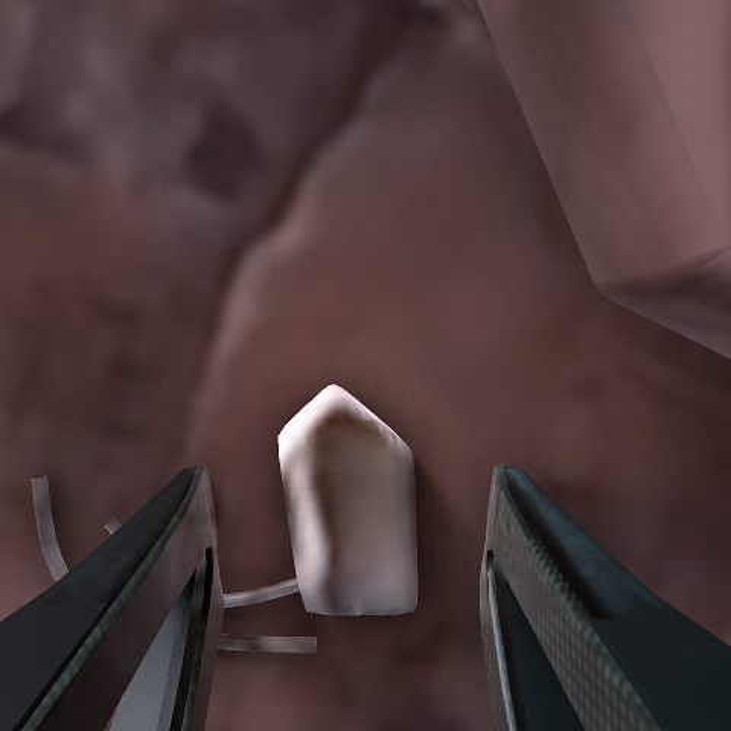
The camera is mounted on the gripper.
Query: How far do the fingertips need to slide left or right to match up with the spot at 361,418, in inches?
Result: Right 0.1 in.
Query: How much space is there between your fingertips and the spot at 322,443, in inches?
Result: 0.4 in.
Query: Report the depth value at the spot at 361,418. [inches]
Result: 4.1 in.
